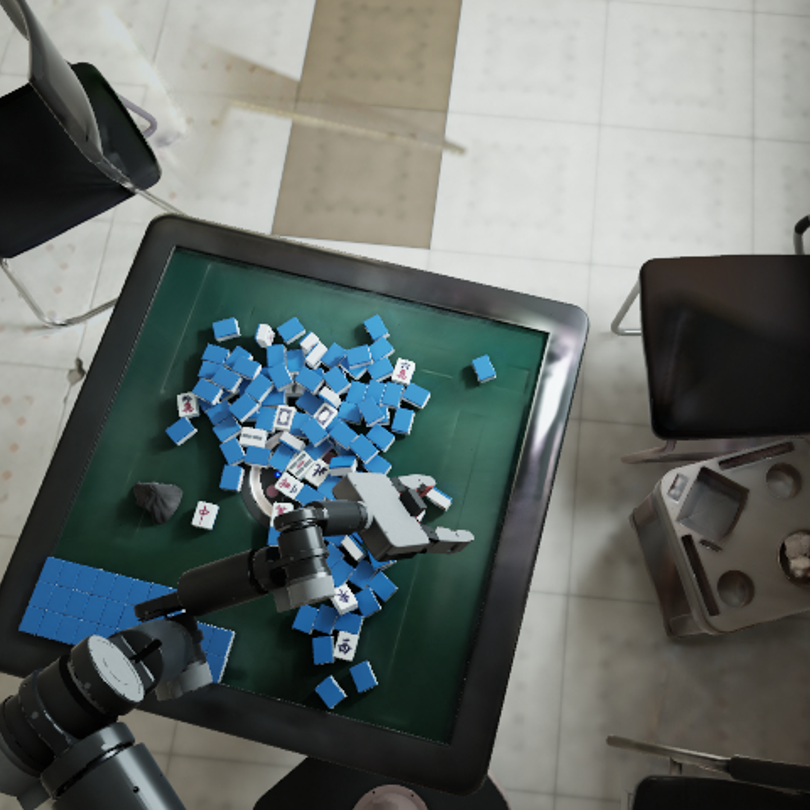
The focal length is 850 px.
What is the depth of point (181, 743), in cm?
221.9
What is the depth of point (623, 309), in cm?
242.2
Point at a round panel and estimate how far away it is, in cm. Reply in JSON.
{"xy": [262, 480], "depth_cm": 164.0}
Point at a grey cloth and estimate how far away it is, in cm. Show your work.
Pixel: (162, 507)
Edge pixels: (137, 503), (178, 503)
Size in pixels = 178 − 137 = 41 px
Actual size ≈ 7.7 cm
Depth = focal length × actual size ÷ size in pixels = 850 × 7.7 ÷ 41 = 159.6 cm
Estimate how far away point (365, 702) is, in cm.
152.0
